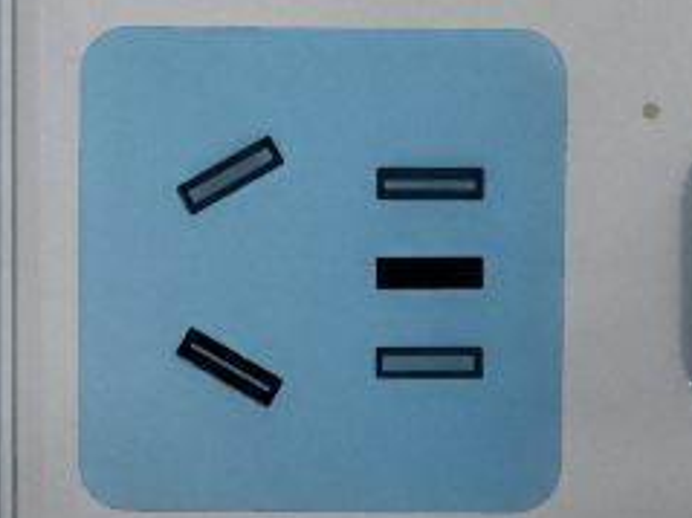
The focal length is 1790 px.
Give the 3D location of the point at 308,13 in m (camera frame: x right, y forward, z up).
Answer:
(-0.003, 0.125, 0.017)

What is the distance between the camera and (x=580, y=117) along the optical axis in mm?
126

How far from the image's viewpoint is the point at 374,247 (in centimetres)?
12.6

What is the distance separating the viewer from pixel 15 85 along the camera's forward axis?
0.125 meters

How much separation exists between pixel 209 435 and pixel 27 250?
1.8 cm

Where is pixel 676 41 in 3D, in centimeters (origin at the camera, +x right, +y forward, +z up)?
(2.3, 12.6, 1.5)

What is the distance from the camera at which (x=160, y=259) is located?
12.6cm

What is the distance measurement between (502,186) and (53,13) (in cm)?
3.4

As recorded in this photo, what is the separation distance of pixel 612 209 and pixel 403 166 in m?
0.015

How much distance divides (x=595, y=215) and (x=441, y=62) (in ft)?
0.050

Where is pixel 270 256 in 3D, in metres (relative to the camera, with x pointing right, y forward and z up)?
(-0.005, 0.126, 0.000)

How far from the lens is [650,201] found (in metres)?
0.126

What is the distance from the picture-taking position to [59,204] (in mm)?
125

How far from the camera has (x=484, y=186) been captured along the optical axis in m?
0.126

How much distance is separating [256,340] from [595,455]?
0.083 feet

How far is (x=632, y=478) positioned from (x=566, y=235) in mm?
18

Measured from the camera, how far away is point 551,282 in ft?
0.415

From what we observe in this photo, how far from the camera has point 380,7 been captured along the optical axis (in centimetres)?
12.5
